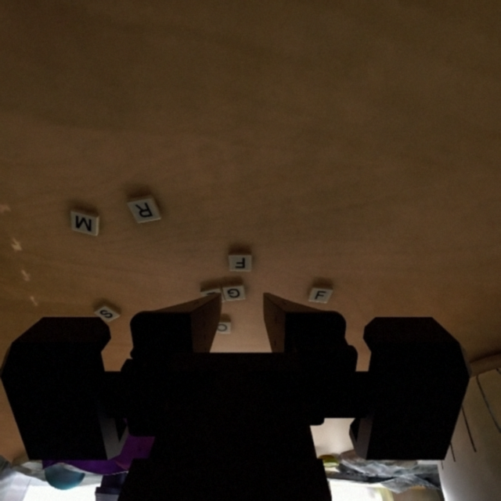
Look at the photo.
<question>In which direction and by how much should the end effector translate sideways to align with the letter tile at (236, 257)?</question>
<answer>left 0.5cm</answer>
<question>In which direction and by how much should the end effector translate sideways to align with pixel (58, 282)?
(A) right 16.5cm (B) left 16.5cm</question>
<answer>B</answer>
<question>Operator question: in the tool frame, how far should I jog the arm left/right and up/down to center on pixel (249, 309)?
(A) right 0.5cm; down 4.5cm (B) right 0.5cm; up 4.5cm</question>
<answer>A</answer>
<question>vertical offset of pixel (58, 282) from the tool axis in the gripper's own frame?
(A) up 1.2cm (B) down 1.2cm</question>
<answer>B</answer>
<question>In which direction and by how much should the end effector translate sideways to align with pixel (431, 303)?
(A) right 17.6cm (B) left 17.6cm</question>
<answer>A</answer>
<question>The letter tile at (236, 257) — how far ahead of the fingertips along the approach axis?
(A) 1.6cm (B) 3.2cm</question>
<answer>B</answer>
